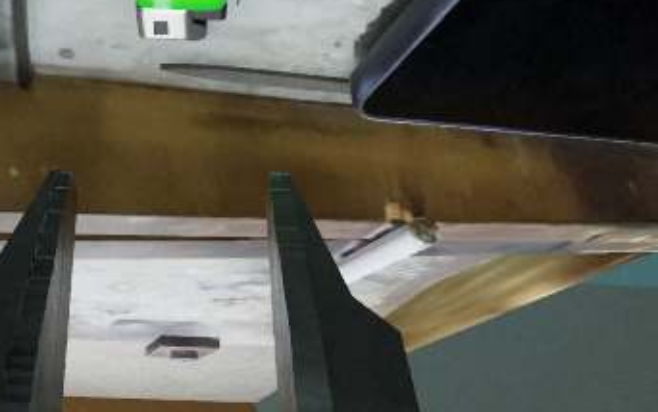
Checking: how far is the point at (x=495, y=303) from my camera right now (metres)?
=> 0.732 m
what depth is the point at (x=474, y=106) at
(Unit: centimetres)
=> 20.1 cm
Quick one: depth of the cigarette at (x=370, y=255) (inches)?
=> 8.7 in
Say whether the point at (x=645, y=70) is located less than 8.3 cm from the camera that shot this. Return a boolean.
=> false
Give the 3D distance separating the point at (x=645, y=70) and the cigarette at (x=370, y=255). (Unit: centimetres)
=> 9.3 cm
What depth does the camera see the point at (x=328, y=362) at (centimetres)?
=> 8.4 cm
